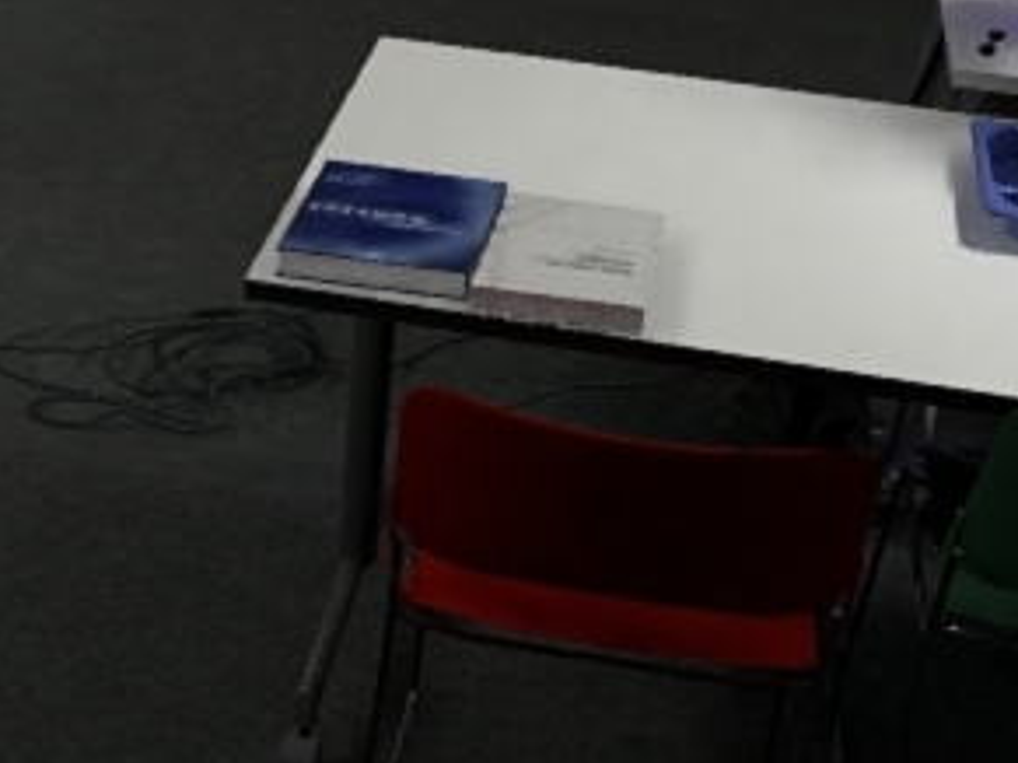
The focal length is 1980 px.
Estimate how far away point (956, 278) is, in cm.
223.4
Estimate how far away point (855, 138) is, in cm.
254.3
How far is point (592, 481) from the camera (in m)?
1.94
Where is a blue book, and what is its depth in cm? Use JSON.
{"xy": [341, 204], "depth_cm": 223.0}
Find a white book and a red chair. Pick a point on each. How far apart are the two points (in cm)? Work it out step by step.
White book: pixel (599, 278), depth ≈ 212.0 cm
Red chair: pixel (771, 523), depth ≈ 195.4 cm
Offset across the image ≈ 29.9 cm
Depth offset = 212.0 - 195.4 = 16.6 cm
Distance = sqrt(offset across the image^2 + depth offset^2) = sqrt(29.9^2 + 16.6^2) = 34.2 cm
